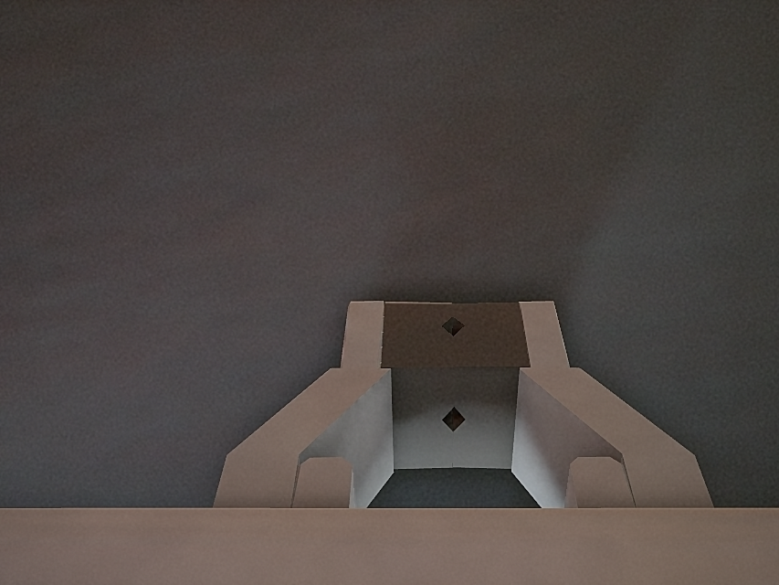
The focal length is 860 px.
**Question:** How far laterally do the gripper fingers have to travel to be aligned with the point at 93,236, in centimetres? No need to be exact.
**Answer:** From here, 6 cm to the left.

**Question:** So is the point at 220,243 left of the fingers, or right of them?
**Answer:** For the point at 220,243, it's left.

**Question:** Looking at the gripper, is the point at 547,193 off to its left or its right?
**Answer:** My answer: right.

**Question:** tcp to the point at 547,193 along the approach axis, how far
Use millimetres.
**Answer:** Roughly 24 mm ahead of the tips.

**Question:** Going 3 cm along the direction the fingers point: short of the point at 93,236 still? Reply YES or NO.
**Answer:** NO

